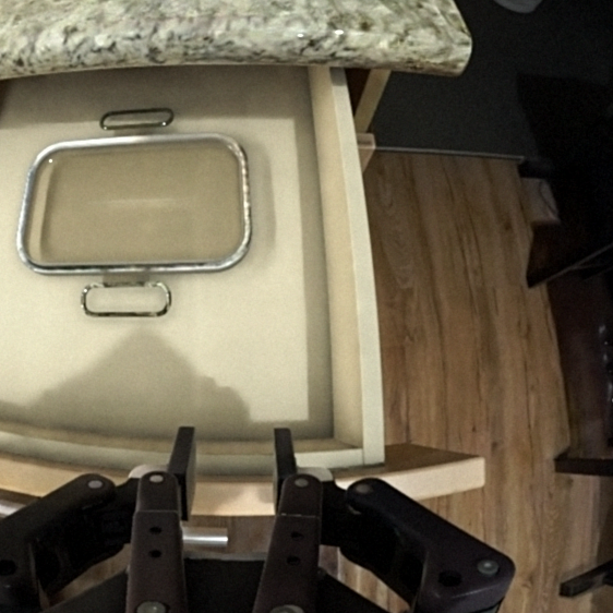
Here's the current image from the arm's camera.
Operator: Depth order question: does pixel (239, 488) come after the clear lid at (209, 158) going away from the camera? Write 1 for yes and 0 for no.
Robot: 0
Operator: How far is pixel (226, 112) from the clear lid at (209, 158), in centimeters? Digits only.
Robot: 5.8
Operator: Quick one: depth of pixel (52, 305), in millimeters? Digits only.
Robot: 292
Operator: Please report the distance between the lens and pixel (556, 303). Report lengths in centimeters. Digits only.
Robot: 117.9
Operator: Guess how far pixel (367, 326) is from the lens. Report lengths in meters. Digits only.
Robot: 0.245
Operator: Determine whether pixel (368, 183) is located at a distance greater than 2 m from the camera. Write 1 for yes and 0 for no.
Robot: 0
